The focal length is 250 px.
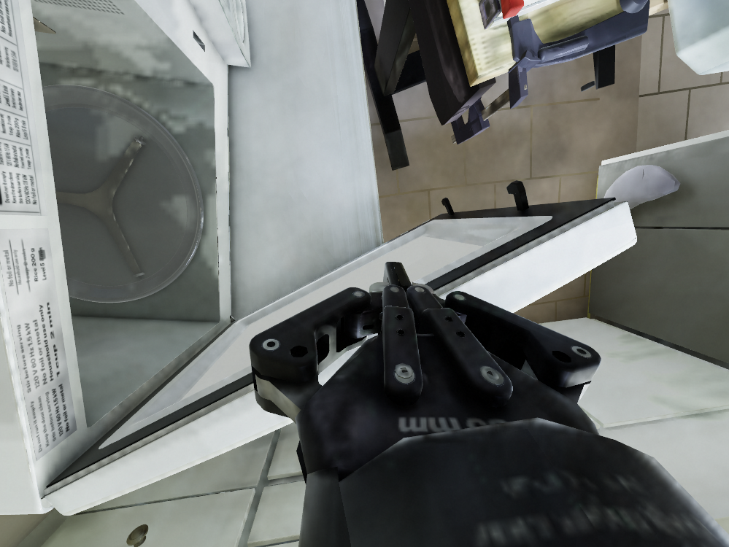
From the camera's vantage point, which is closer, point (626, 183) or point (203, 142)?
point (203, 142)

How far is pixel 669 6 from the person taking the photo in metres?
0.41

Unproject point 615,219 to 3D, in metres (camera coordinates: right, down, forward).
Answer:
(0.158, -0.035, 0.160)

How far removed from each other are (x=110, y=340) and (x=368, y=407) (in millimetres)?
419

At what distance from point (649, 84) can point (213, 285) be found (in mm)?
1969

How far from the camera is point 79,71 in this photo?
0.32 meters

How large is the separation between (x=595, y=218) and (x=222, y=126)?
459 millimetres

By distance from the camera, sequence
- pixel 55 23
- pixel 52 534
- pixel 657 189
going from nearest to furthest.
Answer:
pixel 55 23, pixel 52 534, pixel 657 189

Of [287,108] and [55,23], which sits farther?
[287,108]

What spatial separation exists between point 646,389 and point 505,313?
1.09 m

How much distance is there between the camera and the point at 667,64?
1169 mm

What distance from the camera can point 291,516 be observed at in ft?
1.72

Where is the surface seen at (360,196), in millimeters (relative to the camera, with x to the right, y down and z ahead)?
(-8, -137, 440)

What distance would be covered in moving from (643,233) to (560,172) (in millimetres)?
423

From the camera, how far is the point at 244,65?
14.43 inches

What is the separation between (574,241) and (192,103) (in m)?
0.47

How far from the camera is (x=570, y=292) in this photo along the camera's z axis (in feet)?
4.45

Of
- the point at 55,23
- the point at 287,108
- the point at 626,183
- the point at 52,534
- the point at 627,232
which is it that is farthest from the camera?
the point at 626,183

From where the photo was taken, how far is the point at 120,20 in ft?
0.77

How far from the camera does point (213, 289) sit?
0.39m

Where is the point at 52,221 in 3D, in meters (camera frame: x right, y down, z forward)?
(-0.203, -0.034, 0.160)

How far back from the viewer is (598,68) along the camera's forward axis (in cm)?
102.7
